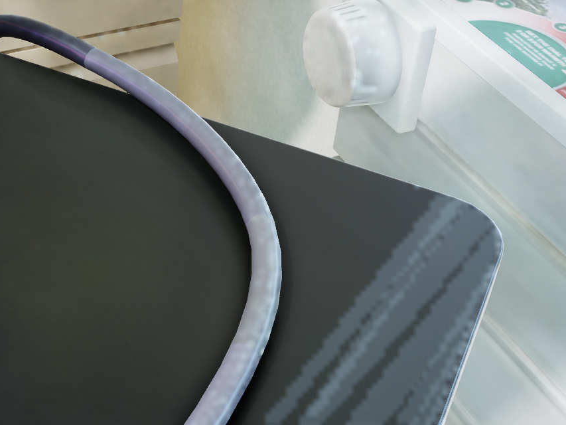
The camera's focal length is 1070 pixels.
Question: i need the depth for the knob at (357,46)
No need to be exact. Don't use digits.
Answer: Sixty-one centimetres

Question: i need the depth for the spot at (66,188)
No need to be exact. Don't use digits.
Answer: Twenty-three centimetres

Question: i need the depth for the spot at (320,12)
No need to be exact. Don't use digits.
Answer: Sixty-three centimetres

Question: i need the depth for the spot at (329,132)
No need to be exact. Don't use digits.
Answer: One hundred centimetres

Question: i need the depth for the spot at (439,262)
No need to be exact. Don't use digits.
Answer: Twenty-two centimetres

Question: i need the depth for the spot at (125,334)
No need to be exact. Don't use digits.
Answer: Twenty centimetres

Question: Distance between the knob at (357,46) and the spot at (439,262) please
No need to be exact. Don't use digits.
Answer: Forty centimetres

